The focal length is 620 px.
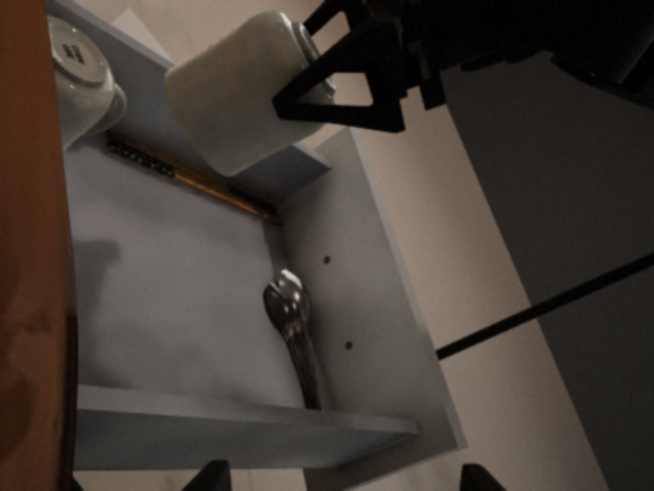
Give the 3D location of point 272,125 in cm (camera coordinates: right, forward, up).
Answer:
(-3.4, 39.0, 7.6)

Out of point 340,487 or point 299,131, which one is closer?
point 299,131

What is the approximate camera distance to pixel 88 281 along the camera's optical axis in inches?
18.09

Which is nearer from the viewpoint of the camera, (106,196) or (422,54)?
(422,54)

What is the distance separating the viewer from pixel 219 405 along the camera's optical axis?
36.9 centimetres

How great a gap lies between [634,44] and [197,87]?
27.7 cm

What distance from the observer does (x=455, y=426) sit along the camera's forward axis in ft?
1.76

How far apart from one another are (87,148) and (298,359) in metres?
0.28

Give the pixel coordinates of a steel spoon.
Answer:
[280,303]

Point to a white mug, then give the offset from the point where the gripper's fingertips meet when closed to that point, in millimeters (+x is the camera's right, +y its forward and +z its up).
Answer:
(206, 109), offset (-79, 280, 127)

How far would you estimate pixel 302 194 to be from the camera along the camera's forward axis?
2.348 feet

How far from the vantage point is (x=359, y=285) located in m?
0.63

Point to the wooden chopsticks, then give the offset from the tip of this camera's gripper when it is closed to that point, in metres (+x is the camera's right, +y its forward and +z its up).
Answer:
(216, 188), offset (-0.119, 0.542, 0.101)

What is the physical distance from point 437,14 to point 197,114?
6.29 inches

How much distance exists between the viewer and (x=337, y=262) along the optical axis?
0.66 metres

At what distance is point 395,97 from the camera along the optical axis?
361mm

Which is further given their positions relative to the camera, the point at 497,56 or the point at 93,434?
the point at 497,56

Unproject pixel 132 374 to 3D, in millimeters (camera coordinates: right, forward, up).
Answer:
(-142, 449, -94)

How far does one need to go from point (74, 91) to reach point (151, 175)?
172 millimetres

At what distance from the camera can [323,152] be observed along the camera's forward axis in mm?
713
